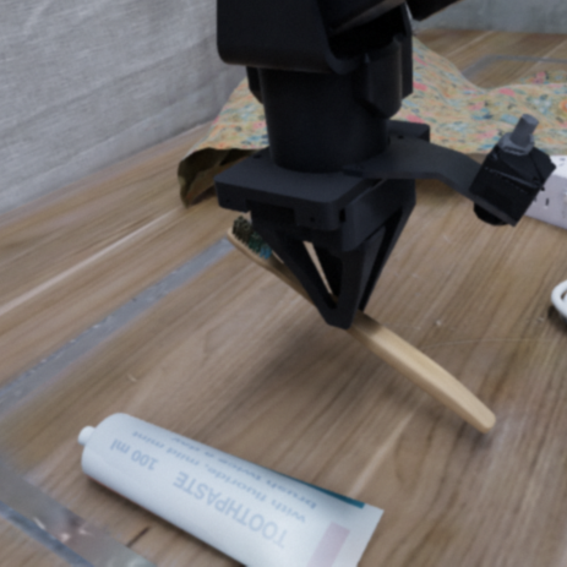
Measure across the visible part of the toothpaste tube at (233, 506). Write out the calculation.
True span ≈ 15.5 cm
Endpoints: (83, 451), (362, 555)
Span in the image = √((362 − 83)² + (555 − 451)²) = 298 px
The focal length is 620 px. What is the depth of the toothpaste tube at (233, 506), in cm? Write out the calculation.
Depth = focal length × true span ÷ span in the image = 620 × 15.5 ÷ 298 = 32.2 cm
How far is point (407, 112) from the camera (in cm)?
66.0
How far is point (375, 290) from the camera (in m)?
0.490
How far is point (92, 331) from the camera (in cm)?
46.5
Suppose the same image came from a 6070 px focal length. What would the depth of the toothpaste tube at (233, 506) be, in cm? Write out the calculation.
Depth = focal length × true span ÷ span in the image = 6070 × 15.5 ÷ 298 = 315.7 cm
